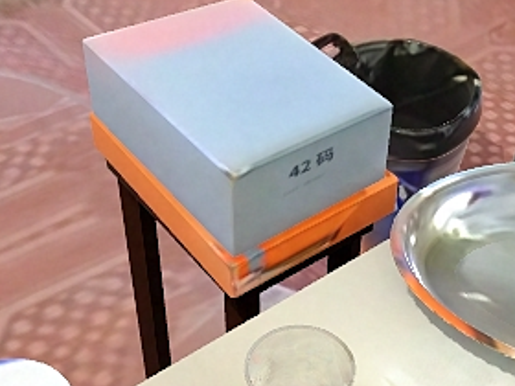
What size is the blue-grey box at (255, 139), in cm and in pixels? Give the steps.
Actual span: about 25.9 cm
Opposite edges: (149, 20), (344, 238)
Span in the image = sqrt((344 - 149)^2 + (238 - 20)^2) = 292 px
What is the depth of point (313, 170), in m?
0.761
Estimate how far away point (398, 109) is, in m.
1.601
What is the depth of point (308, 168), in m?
0.755
